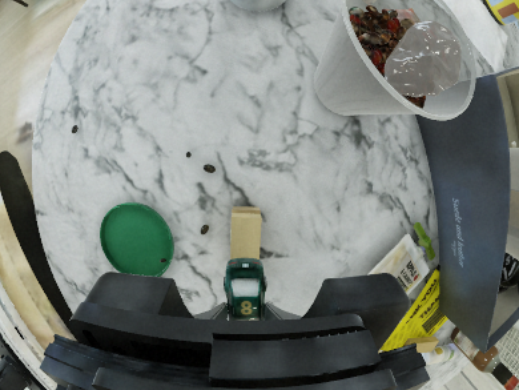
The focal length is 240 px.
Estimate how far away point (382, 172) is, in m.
0.214
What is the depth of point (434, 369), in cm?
28.6
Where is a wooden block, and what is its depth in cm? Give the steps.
Position in the image: (242, 232)
Edge pixels: (230, 236), (260, 236)
Size in pixels = 260 − 230 = 30 px
Real size ≈ 2.6 cm
Depth = focal length × real size / size in pixels = 240 × 2.6 / 30 = 20.8 cm
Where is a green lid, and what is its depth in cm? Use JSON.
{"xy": [121, 238], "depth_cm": 22.5}
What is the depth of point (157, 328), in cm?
3.5
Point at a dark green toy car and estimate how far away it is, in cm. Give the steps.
Position in the image: (245, 286)
Edge pixels: (223, 289), (266, 289)
Size in pixels = 266 − 223 = 43 px
Real size ≈ 2.7 cm
Depth = focal length × real size / size in pixels = 240 × 2.7 / 43 = 15.1 cm
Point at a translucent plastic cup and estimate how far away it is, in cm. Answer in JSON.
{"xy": [355, 73], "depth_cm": 10.4}
